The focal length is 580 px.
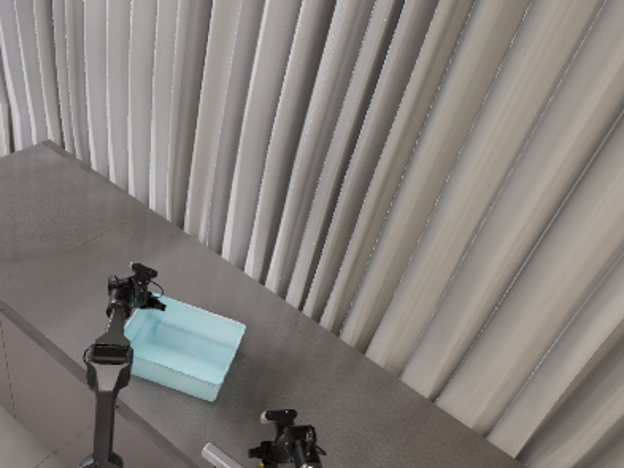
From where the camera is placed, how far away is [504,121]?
4.318 ft

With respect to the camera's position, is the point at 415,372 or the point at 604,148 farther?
the point at 415,372

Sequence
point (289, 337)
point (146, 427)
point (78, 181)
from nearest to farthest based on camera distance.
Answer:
point (146, 427) < point (289, 337) < point (78, 181)

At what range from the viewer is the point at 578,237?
131.2 cm

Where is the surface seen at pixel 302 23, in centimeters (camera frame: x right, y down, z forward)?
(-2.4, -53.4, 149.3)

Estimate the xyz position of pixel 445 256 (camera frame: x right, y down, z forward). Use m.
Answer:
(0.377, 0.064, 1.628)

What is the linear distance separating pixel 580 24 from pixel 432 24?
305 mm

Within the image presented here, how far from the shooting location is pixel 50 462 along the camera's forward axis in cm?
220.5

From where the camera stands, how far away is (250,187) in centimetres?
192.1

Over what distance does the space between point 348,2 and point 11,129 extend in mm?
1825

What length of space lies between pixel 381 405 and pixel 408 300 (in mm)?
353

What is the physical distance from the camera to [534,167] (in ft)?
4.284

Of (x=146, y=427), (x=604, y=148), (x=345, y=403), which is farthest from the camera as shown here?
(x=345, y=403)

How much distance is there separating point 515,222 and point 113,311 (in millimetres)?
1001

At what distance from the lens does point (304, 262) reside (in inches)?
72.99

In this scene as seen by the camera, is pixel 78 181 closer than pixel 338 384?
No

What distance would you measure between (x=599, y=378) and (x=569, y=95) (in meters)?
0.743

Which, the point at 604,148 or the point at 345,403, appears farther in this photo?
the point at 345,403

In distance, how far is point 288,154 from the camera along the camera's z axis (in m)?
1.730

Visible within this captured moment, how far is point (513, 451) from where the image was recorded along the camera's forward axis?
171.0 centimetres

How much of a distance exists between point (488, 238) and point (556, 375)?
0.408 meters

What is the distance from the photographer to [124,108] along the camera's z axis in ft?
6.901

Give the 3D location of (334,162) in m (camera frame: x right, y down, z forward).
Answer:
(0.062, -0.196, 1.612)
